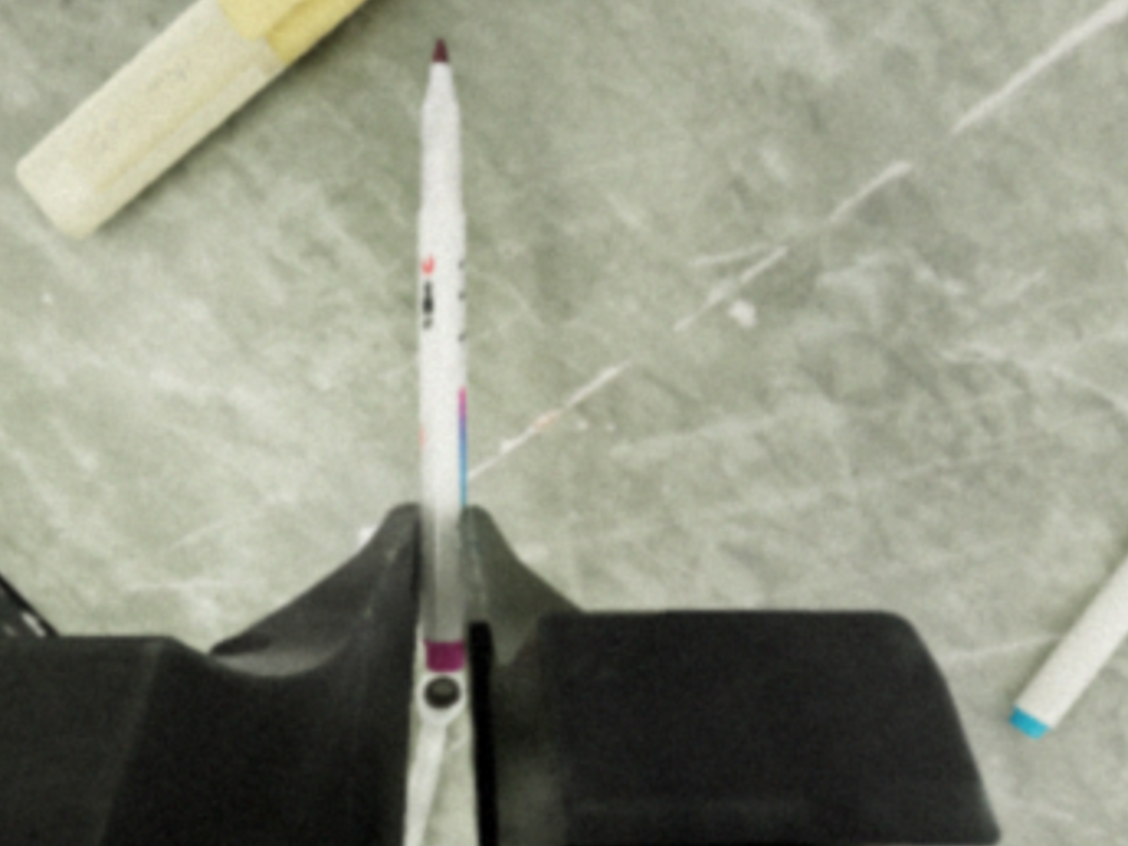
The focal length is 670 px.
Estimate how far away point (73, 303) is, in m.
0.209
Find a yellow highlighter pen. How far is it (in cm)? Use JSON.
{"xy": [129, 142], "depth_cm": 18.3}
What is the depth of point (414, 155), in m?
0.198
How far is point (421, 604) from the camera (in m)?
0.149
